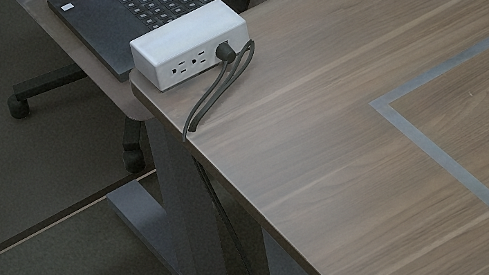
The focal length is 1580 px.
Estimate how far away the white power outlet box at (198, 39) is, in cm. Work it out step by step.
Actual size ≈ 15.1 cm
Opposite edges: (139, 69), (242, 18)
Size in the image = √((242 − 139)² + (69 − 18)²) = 115 px
Distance from the camera = focal length × actual size ÷ size in the image = 1580 × 15.1 ÷ 115 = 207.5 cm
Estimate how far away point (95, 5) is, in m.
2.38
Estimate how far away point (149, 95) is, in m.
2.04
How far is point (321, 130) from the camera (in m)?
1.95
